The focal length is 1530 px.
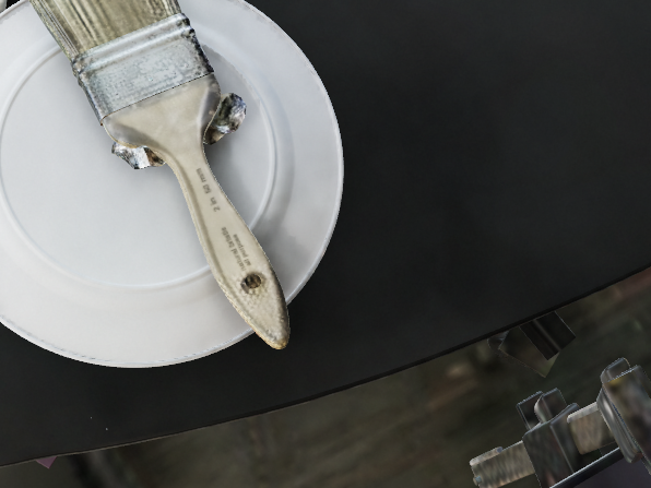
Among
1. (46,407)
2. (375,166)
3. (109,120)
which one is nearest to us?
(109,120)

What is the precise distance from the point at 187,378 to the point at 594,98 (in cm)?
26.4

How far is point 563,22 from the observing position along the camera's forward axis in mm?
828

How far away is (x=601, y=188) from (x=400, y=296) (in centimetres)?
12.4

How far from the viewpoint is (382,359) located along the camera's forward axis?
0.766 meters

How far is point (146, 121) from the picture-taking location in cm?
68.9

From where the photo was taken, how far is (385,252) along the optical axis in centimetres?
78.2

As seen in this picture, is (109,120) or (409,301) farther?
(409,301)

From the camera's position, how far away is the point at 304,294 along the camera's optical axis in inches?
30.34

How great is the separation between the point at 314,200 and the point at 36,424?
0.174 m

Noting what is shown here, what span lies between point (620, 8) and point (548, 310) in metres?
0.176

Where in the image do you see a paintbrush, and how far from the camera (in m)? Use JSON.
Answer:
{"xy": [102, 36], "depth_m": 0.695}

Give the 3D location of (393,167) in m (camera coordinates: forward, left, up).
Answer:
(0.794, -0.035, 0.040)

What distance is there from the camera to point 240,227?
68.3 centimetres

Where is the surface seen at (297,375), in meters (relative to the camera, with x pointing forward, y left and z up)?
(0.759, 0.014, -0.065)

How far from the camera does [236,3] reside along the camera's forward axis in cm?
73.2

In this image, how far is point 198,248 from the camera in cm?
68.8

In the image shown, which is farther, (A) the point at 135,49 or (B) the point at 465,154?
(B) the point at 465,154
